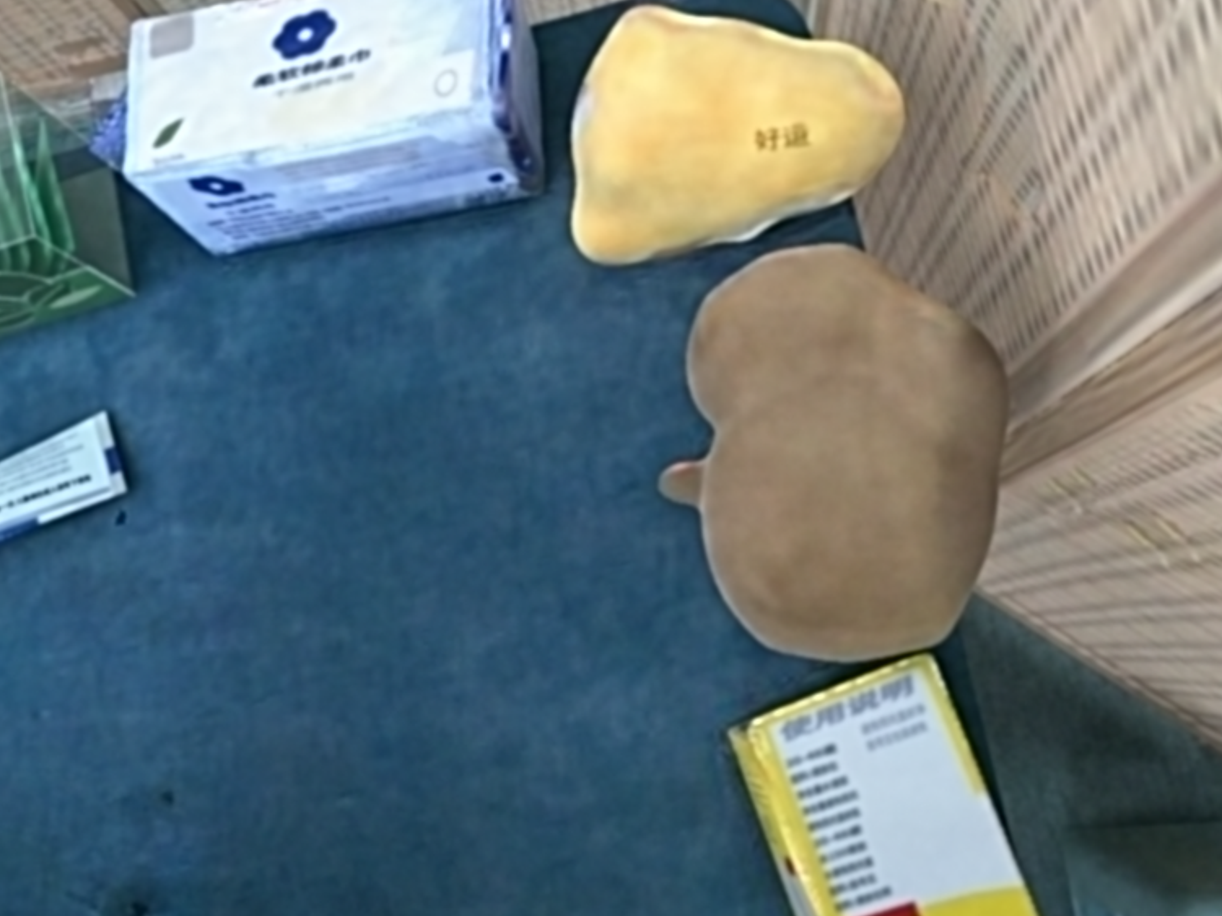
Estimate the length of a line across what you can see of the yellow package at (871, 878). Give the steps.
True size ≈ 10.9 cm
Edges: (793, 909), (1000, 827)
Size in pixels = √((1000 − 793)² + (909 − 827)²) = 223 px
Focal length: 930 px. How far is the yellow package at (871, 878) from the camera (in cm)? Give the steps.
Depth = focal length × true size ÷ size in pixels = 930 × 10.9 ÷ 223 = 45.5 cm
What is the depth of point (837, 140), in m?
0.478
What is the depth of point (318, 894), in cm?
52.2
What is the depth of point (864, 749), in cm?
45.0
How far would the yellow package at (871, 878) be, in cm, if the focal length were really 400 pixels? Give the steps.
Depth = focal length × true size ÷ size in pixels = 400 × 10.9 ÷ 223 = 19.6 cm
